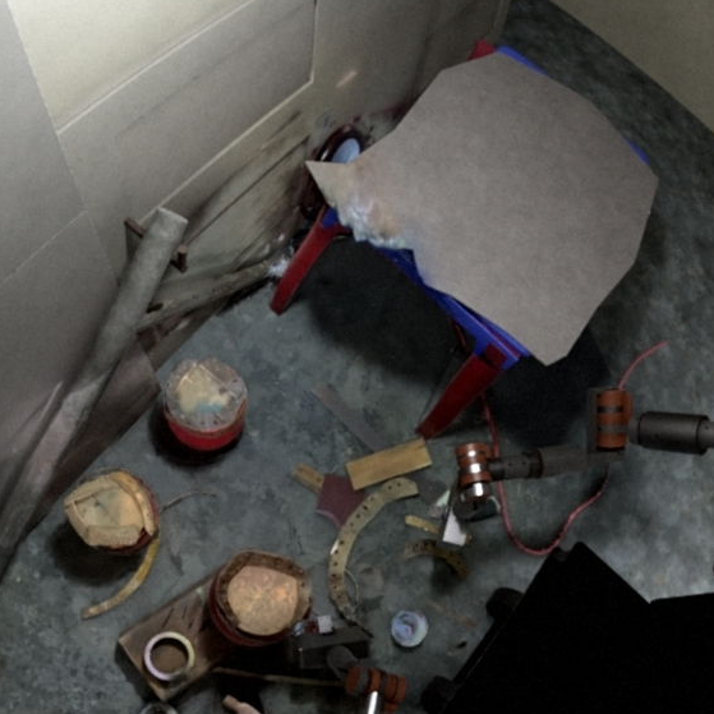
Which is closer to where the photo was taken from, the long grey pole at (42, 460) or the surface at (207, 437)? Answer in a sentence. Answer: Weighing the long grey pole at (42, 460) against the surface at (207, 437) for camera distance, the nearer is the long grey pole at (42, 460).
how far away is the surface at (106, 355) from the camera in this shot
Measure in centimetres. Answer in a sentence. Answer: In camera coordinates, the surface at (106, 355) has a depth of 106.3 cm.
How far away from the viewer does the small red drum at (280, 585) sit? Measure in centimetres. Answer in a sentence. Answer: Relative to the camera, the small red drum at (280, 585) sits at a depth of 114.7 cm.
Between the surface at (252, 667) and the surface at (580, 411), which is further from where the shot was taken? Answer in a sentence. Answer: Of the surface at (580, 411) and the surface at (252, 667), the more distant from the viewpoint is the surface at (580, 411).
